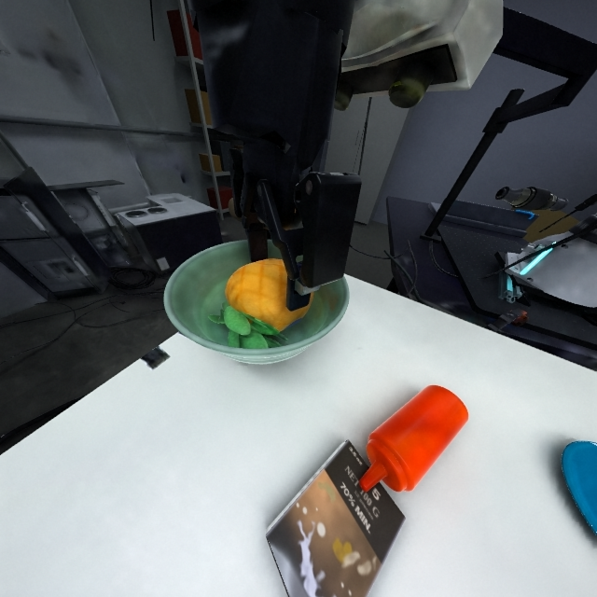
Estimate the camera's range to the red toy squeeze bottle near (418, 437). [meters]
0.127 meters
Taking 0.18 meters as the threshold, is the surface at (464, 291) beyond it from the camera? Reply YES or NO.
YES
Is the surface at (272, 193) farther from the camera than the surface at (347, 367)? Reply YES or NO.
NO
